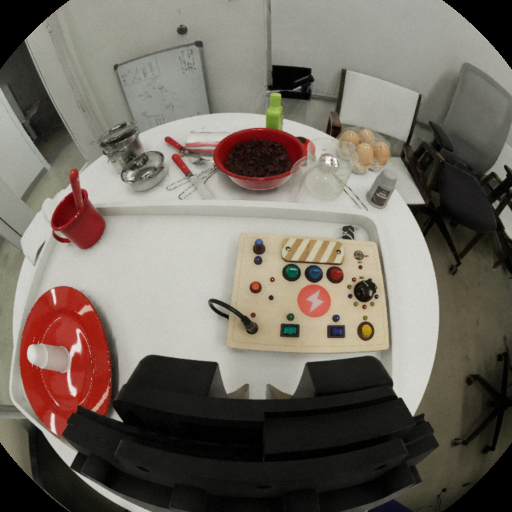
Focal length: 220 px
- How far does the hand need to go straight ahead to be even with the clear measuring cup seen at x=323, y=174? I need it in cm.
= 21.9
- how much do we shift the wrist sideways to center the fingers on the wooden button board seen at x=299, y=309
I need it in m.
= right by 0.047
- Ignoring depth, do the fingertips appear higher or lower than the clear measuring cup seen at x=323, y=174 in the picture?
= Lower
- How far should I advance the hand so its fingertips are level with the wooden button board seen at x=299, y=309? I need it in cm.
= 10.9
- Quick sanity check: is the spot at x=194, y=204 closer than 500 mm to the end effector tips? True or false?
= True
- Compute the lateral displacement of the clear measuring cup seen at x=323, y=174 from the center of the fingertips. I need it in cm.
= right by 9.8
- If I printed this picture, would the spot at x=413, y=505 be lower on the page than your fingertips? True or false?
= True
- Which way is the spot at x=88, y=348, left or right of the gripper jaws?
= left
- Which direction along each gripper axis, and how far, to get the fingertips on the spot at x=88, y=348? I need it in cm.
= left by 25.6, down by 7.2, forward by 8.5
